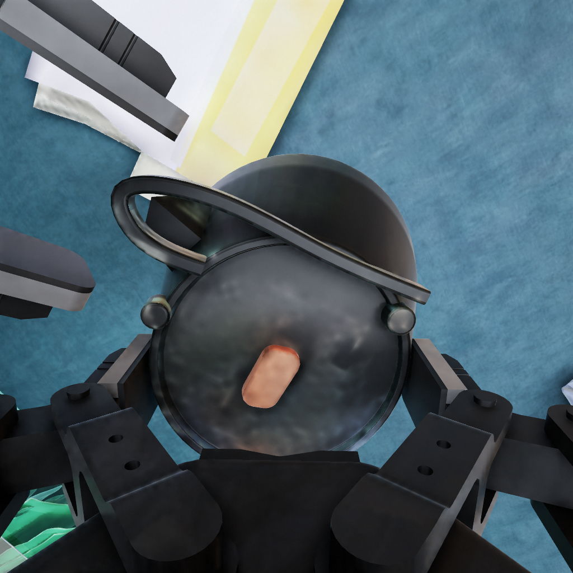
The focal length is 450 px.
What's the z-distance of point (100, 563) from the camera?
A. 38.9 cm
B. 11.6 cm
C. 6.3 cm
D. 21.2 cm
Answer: C
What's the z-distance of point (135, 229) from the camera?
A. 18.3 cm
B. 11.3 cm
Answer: B
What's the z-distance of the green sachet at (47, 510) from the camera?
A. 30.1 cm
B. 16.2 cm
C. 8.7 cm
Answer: A
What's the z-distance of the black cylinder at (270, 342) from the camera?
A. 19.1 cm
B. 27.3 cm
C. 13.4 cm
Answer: C
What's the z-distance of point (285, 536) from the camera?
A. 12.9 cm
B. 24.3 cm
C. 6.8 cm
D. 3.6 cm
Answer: C
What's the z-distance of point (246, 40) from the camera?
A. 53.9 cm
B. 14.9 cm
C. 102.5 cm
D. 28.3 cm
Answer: D
